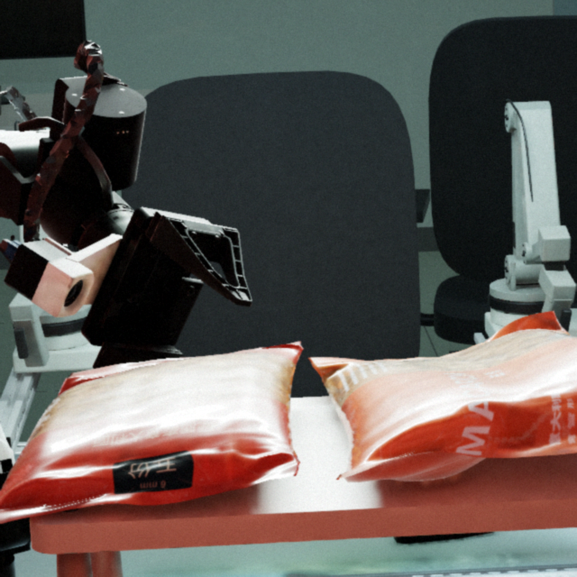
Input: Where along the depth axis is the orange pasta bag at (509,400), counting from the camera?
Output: 0.91 m.
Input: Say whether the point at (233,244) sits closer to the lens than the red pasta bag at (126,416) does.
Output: Nope.
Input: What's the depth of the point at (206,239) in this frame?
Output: 1.21 m.
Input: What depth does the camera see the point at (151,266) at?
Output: 1.22 m.
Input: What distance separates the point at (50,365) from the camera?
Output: 2.30 m.
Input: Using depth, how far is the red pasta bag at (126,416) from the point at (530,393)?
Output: 0.21 m.
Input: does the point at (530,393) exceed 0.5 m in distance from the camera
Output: Yep.
